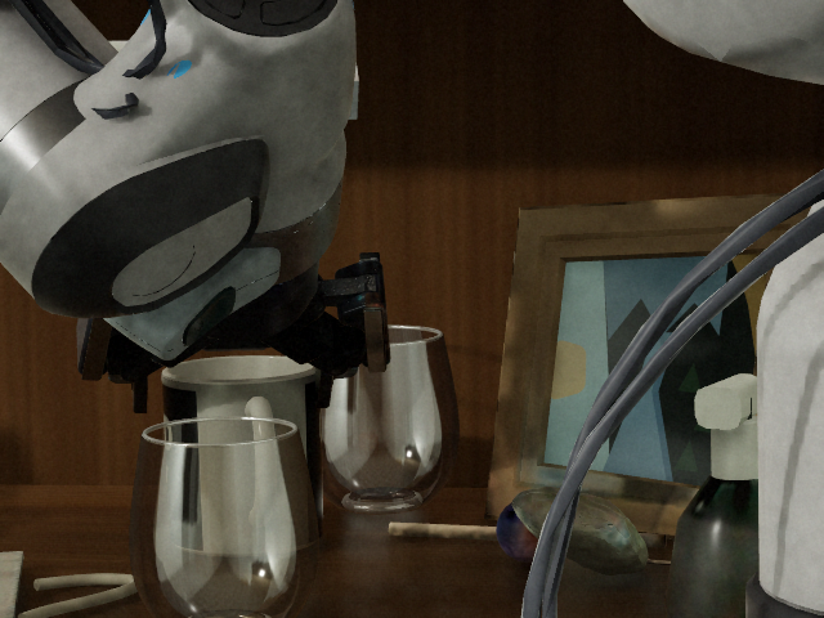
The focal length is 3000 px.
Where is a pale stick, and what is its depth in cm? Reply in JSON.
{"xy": [491, 532], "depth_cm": 152.0}
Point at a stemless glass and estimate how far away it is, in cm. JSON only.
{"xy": [251, 501], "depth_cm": 130.0}
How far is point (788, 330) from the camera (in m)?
0.787
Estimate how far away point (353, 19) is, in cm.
124.0
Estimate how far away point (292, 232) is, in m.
1.309
